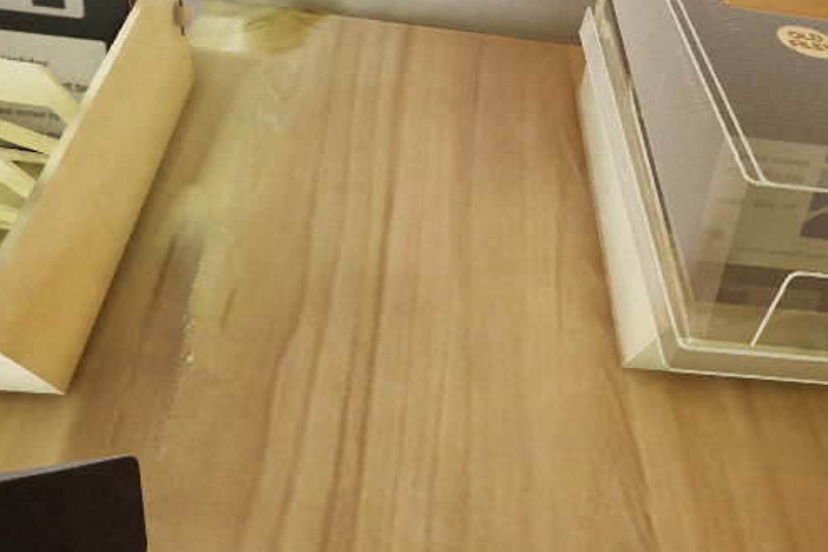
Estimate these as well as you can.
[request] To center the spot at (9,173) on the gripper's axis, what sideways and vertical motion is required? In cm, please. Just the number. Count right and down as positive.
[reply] (-14.9, -3.0)
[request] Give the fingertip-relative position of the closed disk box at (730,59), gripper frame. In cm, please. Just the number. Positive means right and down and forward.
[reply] (9.5, -6.9, 18.8)
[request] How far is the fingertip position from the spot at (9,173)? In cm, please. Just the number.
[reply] 21.2
